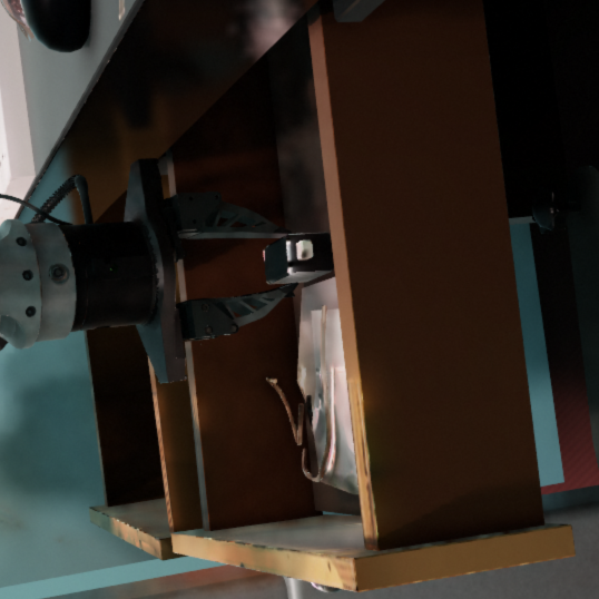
[request] Between the point at (217, 550) and the black charger seen at (307, 266), what's the distance? Report lengths in centimetres. Answer in a sentence.
[reply] The point at (217, 550) and the black charger seen at (307, 266) are 20.2 cm apart.
[request] Can you estimate how far the point at (41, 256) is from the point at (441, 331)? Report lengths in centimetres. Answer in a sentence.
[reply] In the real scene, the point at (441, 331) and the point at (41, 256) are separated by 27.2 cm, point to point.
[request] is the point at (41, 256) closer than 30 cm to the camera
[reply] no
[request] I'd like the distance from the camera to the black charger seen at (307, 266). Report lengths in centimetres. Answer in a sentence.
[reply] The black charger seen at (307, 266) sits 79.6 cm from the camera.
[request] Tell me the distance from the camera to the point at (404, 32). Report lengths in centimetres. Answer in a sentence.
[reply] Seen from the camera, the point at (404, 32) lies at a depth of 57.5 cm.
[request] Which one is more distant from the lens: the point at (441, 331) or the point at (173, 527)? Answer in a sentence.
[reply] Of the point at (441, 331) and the point at (173, 527), the one farther from the camera is the point at (173, 527).
